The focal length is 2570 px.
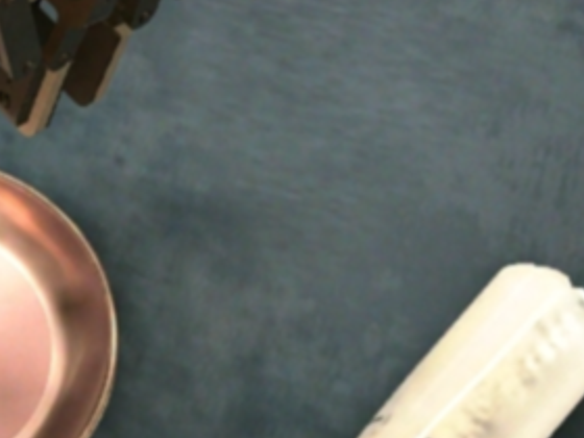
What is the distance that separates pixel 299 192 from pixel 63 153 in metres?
0.086

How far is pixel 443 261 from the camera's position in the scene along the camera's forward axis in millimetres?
915

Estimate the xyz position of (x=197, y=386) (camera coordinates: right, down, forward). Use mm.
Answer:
(-33, 58, 886)

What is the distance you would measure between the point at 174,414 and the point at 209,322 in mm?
37

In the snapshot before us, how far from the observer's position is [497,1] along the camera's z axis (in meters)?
0.964

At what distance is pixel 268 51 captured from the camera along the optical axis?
0.946 meters

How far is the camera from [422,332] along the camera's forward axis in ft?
2.961

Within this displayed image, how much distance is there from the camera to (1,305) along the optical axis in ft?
2.922

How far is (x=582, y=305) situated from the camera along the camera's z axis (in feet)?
2.823

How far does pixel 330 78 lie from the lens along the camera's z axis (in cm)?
94.4

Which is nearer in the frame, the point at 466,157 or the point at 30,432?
the point at 30,432

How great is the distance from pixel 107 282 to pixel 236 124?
86 millimetres

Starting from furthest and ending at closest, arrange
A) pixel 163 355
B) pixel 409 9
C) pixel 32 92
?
pixel 409 9 > pixel 163 355 > pixel 32 92

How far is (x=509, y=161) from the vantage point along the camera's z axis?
935mm

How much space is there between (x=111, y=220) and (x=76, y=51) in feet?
0.357

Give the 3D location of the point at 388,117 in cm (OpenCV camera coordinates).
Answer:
(3.5, -3.7, 93.9)

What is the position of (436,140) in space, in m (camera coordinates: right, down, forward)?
(0.053, -0.028, 0.936)

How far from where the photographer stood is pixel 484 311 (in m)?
0.863

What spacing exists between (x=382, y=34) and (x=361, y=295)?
4.19 inches

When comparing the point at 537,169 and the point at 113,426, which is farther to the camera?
the point at 537,169

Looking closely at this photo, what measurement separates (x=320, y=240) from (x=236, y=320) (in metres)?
0.043

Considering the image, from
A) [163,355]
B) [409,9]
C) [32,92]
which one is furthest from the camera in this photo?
[409,9]

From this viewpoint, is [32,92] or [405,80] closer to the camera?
[32,92]
